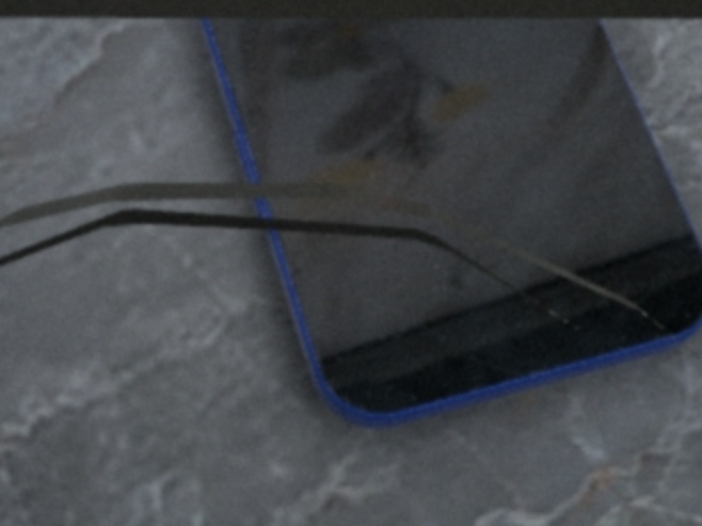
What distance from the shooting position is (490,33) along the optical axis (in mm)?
251

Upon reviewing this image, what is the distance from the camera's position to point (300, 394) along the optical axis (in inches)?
9.09

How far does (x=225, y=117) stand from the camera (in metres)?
0.250

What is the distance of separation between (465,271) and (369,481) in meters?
0.039

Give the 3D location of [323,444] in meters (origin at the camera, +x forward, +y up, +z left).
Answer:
(0.228, -0.030, 0.005)

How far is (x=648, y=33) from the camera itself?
263mm

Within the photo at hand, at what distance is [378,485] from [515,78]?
78mm

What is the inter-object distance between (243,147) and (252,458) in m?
0.054

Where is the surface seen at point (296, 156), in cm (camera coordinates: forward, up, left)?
(23.8, 1.8, 1.0)

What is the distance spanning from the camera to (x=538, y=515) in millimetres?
226

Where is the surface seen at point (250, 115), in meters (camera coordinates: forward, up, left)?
(0.240, 0.026, 0.018)

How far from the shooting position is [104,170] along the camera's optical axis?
0.803ft

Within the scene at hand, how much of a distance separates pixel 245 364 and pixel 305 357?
11mm

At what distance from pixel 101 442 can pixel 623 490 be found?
87 millimetres

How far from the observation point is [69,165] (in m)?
0.245

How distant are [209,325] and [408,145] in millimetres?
47

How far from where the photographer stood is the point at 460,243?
0.767 ft

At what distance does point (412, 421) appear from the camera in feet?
0.756
